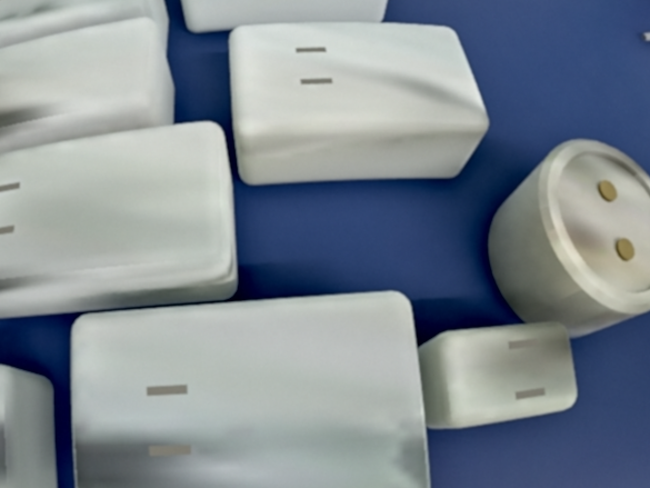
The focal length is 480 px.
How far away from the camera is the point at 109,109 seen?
0.092 m

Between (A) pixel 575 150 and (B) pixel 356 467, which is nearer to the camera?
(B) pixel 356 467

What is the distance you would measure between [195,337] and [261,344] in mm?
11

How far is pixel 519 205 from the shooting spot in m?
0.104

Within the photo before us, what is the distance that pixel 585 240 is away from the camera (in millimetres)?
92

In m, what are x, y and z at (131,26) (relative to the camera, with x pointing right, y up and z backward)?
(-0.044, 0.053, -0.100)

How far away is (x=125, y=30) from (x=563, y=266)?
109 millimetres

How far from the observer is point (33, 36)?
102mm

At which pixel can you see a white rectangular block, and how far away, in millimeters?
[162, 195], 86 millimeters

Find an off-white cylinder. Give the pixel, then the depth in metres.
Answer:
(605,228), 0.094 metres

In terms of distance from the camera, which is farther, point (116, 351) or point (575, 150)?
point (575, 150)

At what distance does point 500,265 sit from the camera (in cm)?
11.2

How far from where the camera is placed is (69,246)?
8.0 centimetres

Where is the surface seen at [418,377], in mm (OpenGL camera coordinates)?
(16, -22, -79)

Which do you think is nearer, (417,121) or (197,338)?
(197,338)

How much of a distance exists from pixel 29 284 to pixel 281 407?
0.054 m

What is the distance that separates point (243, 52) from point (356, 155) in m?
0.035

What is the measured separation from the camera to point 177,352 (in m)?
0.075

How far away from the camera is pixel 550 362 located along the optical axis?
0.291 ft
